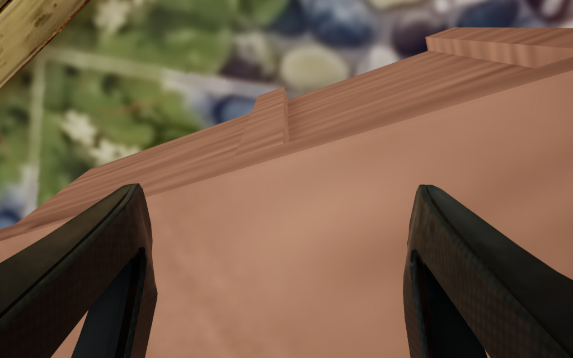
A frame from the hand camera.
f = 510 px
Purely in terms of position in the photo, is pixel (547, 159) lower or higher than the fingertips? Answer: Higher
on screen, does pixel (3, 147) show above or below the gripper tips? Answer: Above
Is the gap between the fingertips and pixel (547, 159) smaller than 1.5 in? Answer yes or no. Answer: No
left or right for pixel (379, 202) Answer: Right
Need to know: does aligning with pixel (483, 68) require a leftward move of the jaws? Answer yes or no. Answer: No
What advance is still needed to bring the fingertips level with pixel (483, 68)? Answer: ~14.2 cm
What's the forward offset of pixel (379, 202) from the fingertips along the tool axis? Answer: ~4.5 cm
